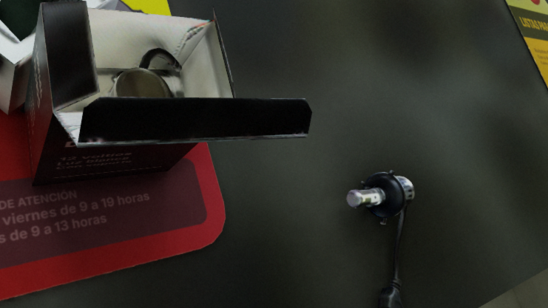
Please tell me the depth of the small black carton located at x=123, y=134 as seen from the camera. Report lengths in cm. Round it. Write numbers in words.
fourteen centimetres

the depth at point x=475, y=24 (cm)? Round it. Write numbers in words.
sixty-nine centimetres

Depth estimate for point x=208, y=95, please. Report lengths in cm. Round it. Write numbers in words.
twenty-five centimetres

